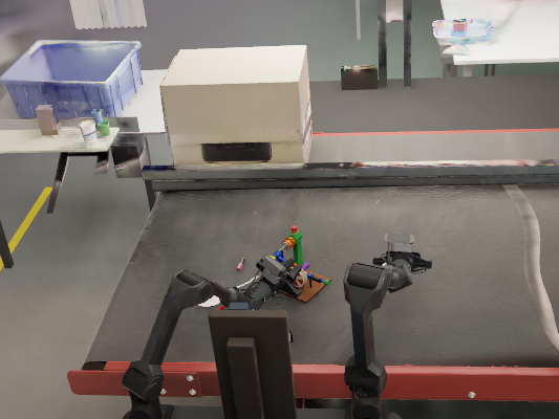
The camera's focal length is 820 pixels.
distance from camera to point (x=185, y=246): 2.8 meters
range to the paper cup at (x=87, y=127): 3.6 meters
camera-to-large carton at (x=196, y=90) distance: 3.0 meters
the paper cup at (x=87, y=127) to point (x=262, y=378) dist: 2.0 meters
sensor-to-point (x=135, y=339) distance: 2.4 meters
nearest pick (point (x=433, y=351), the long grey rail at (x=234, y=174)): point (x=433, y=351)
